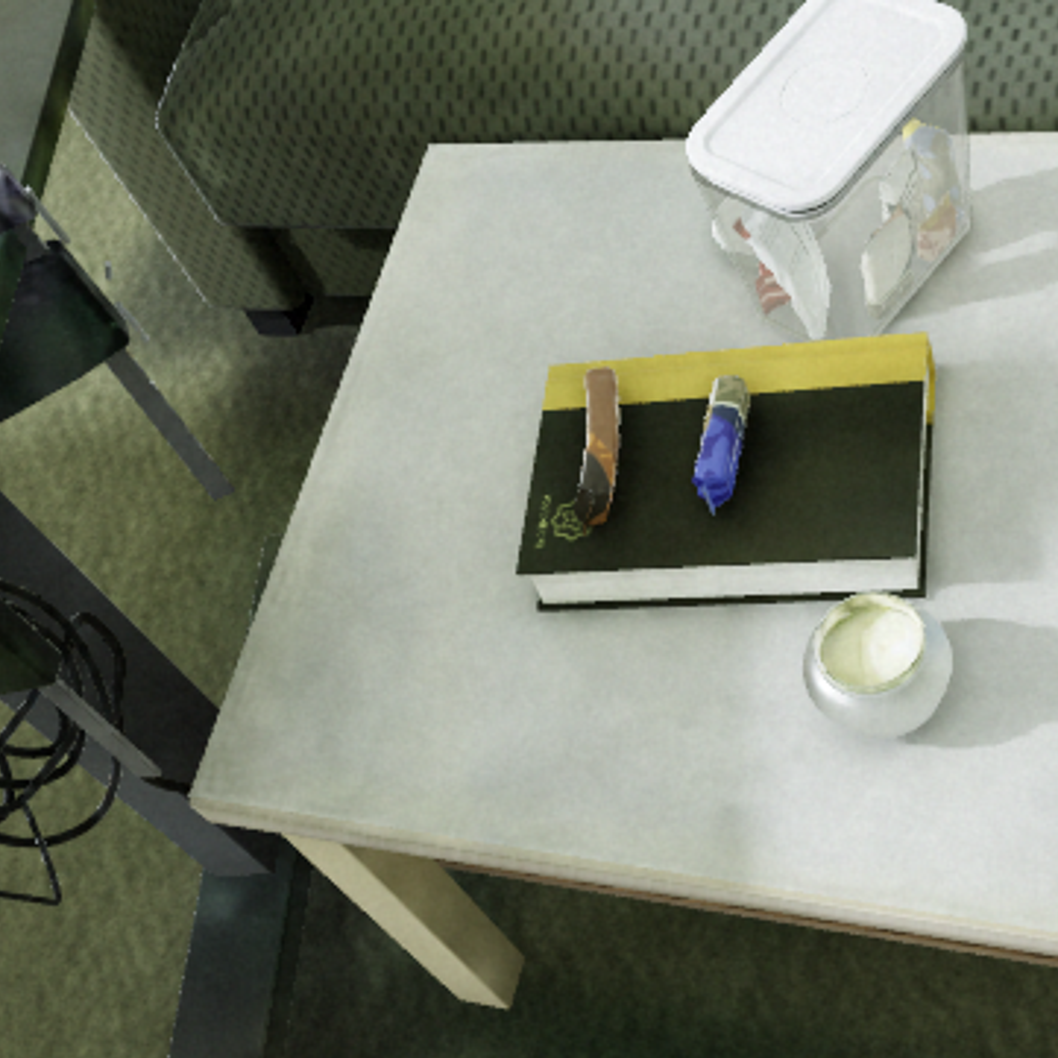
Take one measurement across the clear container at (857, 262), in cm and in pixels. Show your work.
Real span ≈ 15.6 cm
Edge pixels: (735, 269), (969, 170)
Apparent span = √((969 - 735)² + (269 - 170)²) = 254 px
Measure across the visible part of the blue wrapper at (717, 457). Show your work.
Real span ≈ 8.3 cm
Edge pixels: (708, 503), (735, 375)
Apparent span = √((735 - 708)² + (503 - 375)²) = 131 px
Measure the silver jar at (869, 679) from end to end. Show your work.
Real span ≈ 7.9 cm
Edge pixels: (844, 729), (909, 601)
Apparent span = √((909 - 844)² + (729 - 601)²) = 144 px
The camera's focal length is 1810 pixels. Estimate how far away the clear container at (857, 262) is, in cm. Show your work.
Distance from the camera = focal length × real span / apparent span = 1810 × 15.6 / 254 = 111.2 cm
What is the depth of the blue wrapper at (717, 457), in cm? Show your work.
Distance from the camera = focal length × real span / apparent span = 1810 × 8.3 / 131 = 114.7 cm
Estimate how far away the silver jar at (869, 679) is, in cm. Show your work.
Distance from the camera = focal length × real span / apparent span = 1810 × 7.9 / 144 = 99.3 cm
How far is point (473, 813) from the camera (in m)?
1.103
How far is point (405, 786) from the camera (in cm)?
112.7
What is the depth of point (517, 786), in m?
1.101
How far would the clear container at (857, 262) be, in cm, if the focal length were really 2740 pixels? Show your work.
Distance from the camera = focal length × real span / apparent span = 2740 × 15.6 / 254 = 168.3 cm
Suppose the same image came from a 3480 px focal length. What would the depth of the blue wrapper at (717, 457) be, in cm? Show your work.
Distance from the camera = focal length × real span / apparent span = 3480 × 8.3 / 131 = 220.5 cm
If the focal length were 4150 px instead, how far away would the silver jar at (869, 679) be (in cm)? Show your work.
Distance from the camera = focal length × real span / apparent span = 4150 × 7.9 / 144 = 227.7 cm
